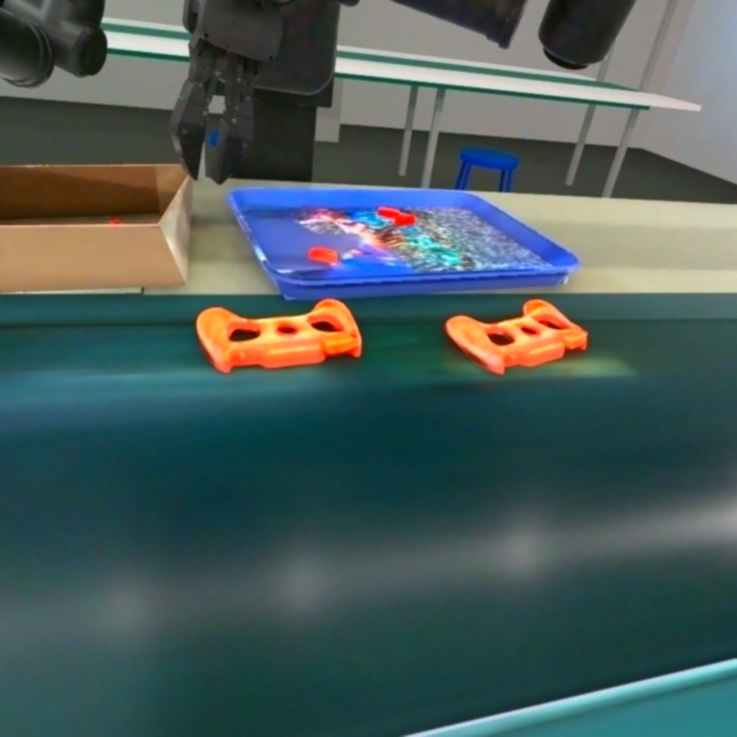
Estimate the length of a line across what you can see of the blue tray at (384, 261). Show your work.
Physical size ≈ 41.0 cm
Edges: (250, 244), (557, 244)
Size in the image = 557 - 250 = 307 px
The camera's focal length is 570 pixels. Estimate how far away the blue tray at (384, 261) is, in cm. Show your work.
Depth = focal length * physical size / size in the image = 570 * 41.0 / 307 = 76.1 cm
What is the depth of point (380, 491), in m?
0.379
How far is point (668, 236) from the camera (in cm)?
98.0
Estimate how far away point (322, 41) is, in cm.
74.7
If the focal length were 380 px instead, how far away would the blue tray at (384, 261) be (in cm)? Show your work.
Depth = focal length * physical size / size in the image = 380 * 41.0 / 307 = 50.7 cm
